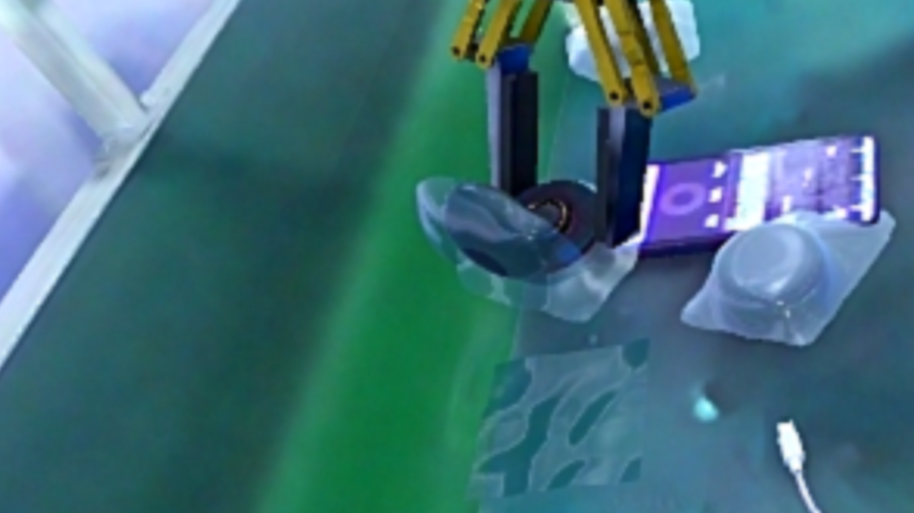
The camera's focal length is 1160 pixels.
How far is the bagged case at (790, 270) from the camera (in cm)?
59.0
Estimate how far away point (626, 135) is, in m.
0.525
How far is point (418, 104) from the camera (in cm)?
89.0
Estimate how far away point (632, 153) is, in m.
0.533
